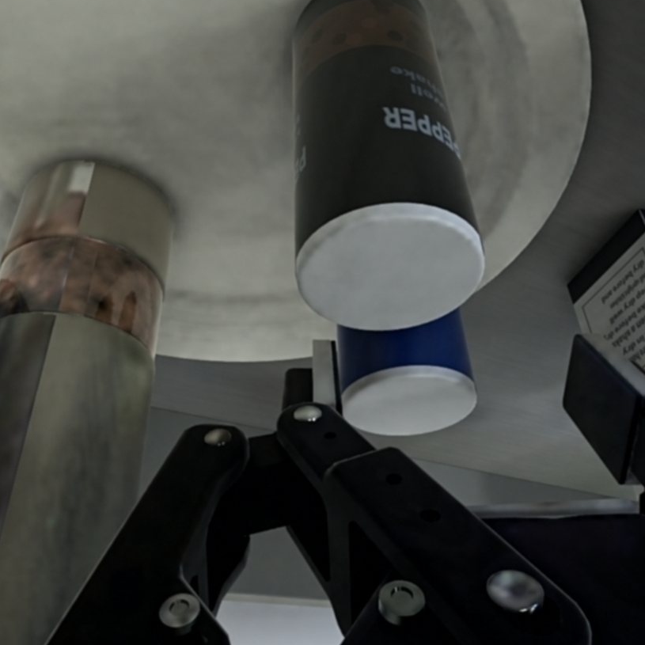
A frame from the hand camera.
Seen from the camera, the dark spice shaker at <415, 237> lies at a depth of 119 millimetres.
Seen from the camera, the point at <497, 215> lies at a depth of 225 millimetres.
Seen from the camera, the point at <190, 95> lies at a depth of 191 millimetres.
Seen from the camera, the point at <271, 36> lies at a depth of 176 millimetres.
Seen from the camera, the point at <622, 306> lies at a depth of 250 millimetres.
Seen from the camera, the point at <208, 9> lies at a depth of 169 millimetres.
